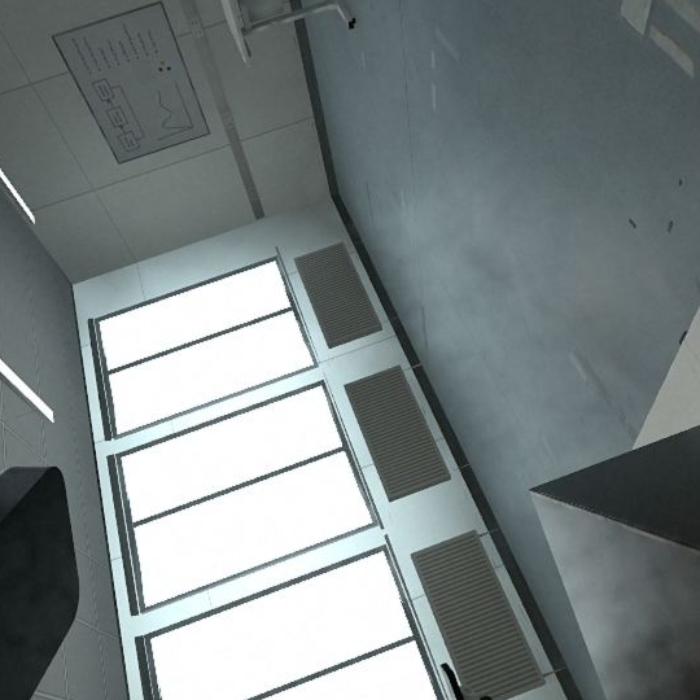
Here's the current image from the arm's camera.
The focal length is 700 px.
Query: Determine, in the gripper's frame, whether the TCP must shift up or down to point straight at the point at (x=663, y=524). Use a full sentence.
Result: To aim directly at the point at (x=663, y=524), the end effector must shift, in its own frame, down.
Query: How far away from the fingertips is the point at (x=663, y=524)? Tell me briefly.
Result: Straight-line range from the fingertips to the point at (x=663, y=524): 24.0cm.
